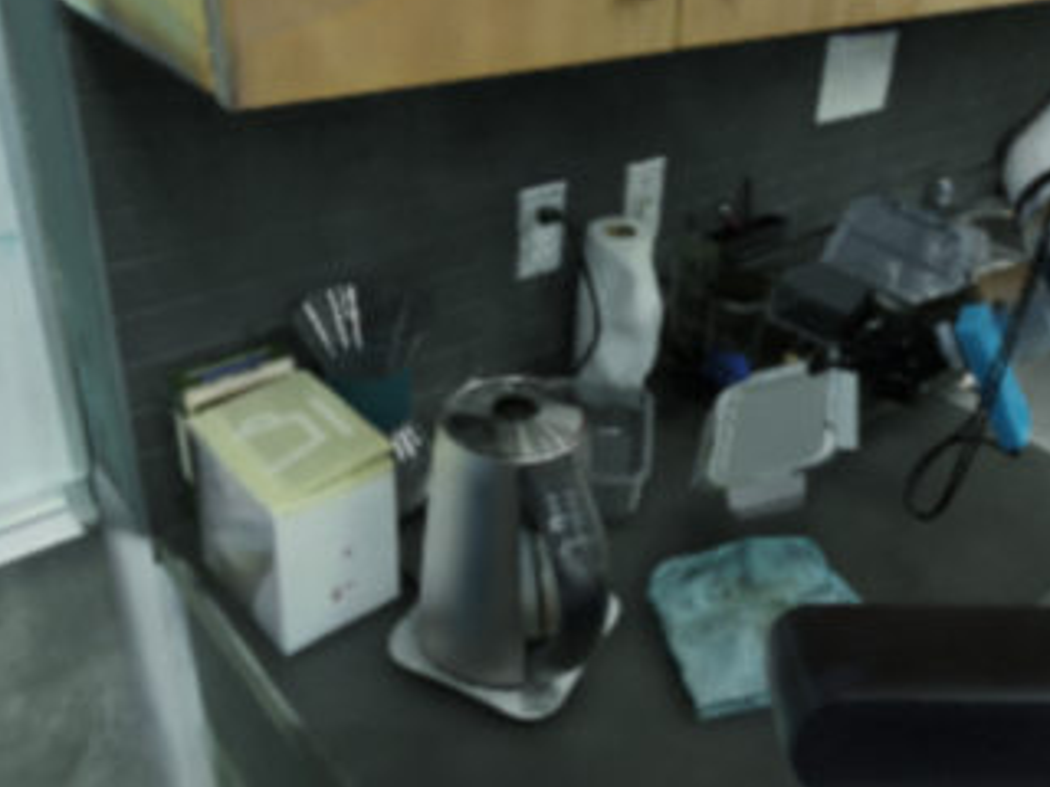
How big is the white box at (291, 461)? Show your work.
Physical size ≈ 24.8 cm
Edges: (277, 364), (318, 639)
Size in the image = √((318 - 277)² + (639 - 364)²) = 278 px
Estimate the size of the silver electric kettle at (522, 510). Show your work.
Physical size ≈ 25.3 cm
Edges: (506, 688), (534, 377)
Size in the image = √((534 - 506)² + (688 - 377)²) = 312 px
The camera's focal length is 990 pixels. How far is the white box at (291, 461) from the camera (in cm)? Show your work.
Depth = focal length × physical size / size in the image = 990 × 24.8 / 278 = 88.3 cm
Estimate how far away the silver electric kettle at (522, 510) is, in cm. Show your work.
Depth = focal length × physical size / size in the image = 990 × 25.3 / 312 = 80.3 cm
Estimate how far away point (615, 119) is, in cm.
118.1
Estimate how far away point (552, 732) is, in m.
0.80
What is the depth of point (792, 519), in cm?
106.8
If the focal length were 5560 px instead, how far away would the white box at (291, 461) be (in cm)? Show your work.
Depth = focal length × physical size / size in the image = 5560 × 24.8 / 278 = 496.0 cm
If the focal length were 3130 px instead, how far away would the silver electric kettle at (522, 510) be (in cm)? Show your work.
Depth = focal length × physical size / size in the image = 3130 × 25.3 / 312 = 253.8 cm
